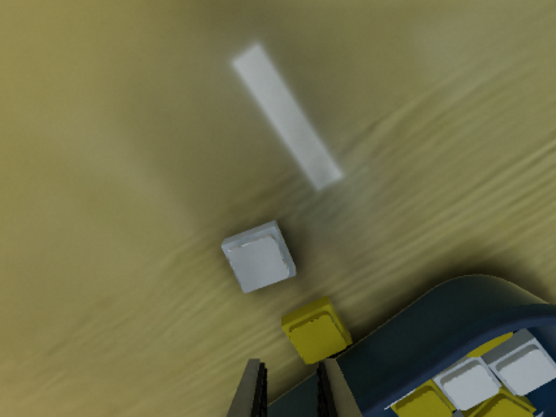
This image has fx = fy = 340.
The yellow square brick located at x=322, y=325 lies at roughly 7.5 in from the camera.
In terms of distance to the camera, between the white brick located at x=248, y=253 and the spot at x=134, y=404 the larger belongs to the spot at x=134, y=404.
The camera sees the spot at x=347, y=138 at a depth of 6.8 in.
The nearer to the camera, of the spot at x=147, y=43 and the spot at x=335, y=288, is the spot at x=147, y=43.
